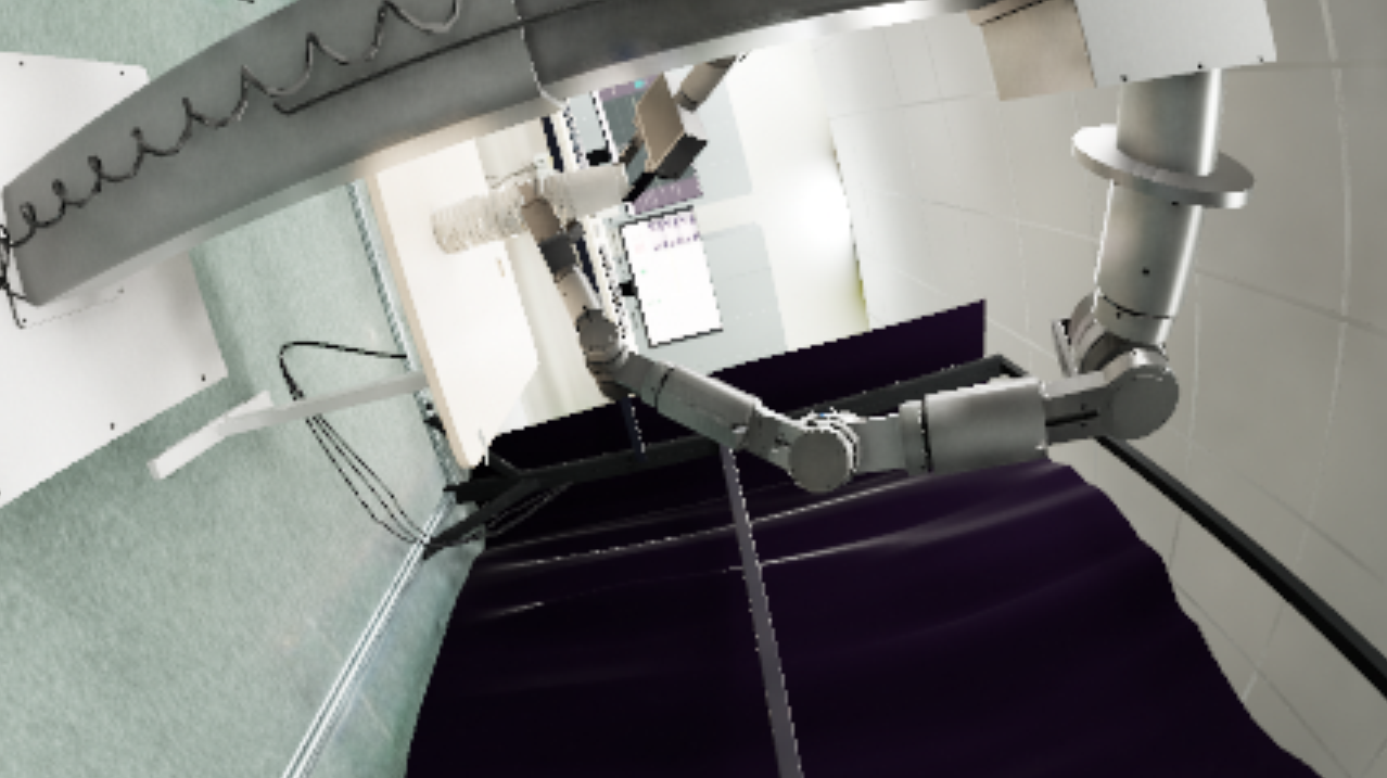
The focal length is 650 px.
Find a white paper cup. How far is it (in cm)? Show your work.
Pixel: (603, 180)
Edges: (567, 196), (627, 181)
Apparent size = √((627 - 567)² + (196 - 181)²) = 62 px
True size ≈ 9.9 cm
Distance from the camera = focal length × true size / apparent size = 650 × 9.9 / 62 = 103.8 cm
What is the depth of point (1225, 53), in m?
0.364
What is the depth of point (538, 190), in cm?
101.3
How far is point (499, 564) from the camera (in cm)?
235.2
